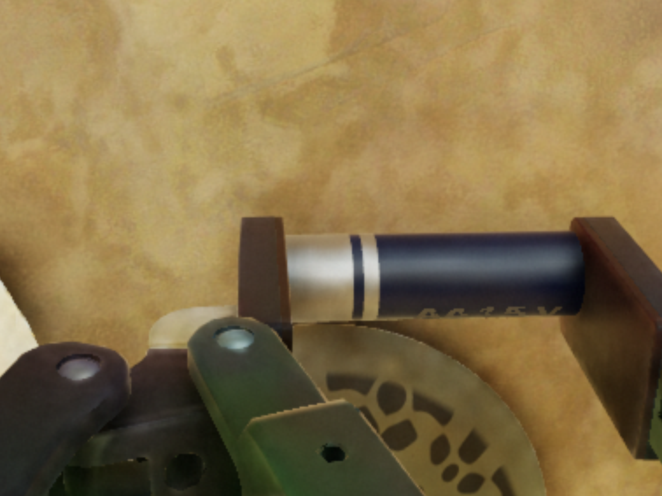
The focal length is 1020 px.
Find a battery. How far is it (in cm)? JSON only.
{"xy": [440, 260], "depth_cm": 16.1}
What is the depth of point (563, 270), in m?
0.160
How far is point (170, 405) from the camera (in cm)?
12.0
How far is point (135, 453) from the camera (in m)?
0.118
